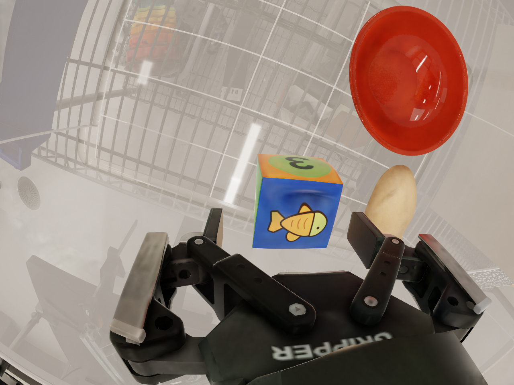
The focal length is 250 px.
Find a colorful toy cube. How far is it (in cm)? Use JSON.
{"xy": [309, 189], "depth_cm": 21.4}
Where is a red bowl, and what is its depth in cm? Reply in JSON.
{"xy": [425, 64], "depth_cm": 22.1}
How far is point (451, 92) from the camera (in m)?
0.212
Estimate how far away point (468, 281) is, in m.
0.073
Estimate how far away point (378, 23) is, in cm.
18.0
